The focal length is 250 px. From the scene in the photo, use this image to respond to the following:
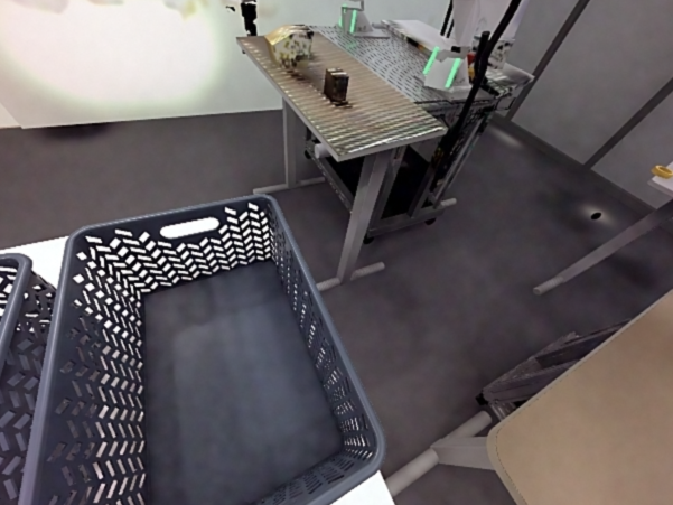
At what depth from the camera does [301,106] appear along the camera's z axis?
2.493ft

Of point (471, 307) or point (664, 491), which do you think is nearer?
point (664, 491)

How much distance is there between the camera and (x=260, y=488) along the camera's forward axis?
242mm

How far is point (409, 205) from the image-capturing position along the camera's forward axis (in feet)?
5.11

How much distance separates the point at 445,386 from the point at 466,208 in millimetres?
1375

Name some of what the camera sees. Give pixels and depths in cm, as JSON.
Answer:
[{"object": "gray plastic basket", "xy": [267, 403], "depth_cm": 28.5}]

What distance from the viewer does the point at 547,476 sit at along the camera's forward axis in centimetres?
27.7

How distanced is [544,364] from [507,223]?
119.5 centimetres

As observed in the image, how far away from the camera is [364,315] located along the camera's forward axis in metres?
1.31

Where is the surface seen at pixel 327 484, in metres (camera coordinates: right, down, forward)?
(-0.006, 0.156, 0.167)

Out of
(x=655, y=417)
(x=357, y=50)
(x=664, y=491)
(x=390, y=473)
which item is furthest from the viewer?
(x=357, y=50)

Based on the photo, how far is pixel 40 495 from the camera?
0.14 meters

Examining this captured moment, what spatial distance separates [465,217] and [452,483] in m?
1.59

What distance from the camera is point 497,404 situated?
0.98 metres

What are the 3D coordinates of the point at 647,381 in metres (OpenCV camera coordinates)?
(0.449, 0.185, 0.361)

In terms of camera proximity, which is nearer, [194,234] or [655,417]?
[194,234]

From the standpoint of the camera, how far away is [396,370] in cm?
116.3

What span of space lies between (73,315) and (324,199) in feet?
5.53
